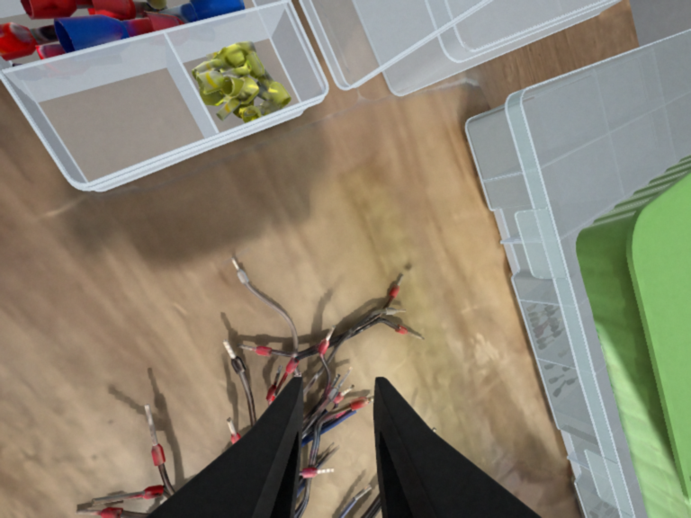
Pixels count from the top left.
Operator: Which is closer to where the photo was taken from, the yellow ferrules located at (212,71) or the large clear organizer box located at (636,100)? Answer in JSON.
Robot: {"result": "yellow ferrules"}
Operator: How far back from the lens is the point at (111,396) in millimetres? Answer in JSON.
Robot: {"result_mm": 143}
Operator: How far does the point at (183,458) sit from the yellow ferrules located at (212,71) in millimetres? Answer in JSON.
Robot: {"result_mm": 159}
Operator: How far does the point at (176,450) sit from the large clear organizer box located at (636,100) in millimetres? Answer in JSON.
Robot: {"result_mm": 321}
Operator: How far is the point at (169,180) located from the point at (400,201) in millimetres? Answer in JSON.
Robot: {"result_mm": 116}
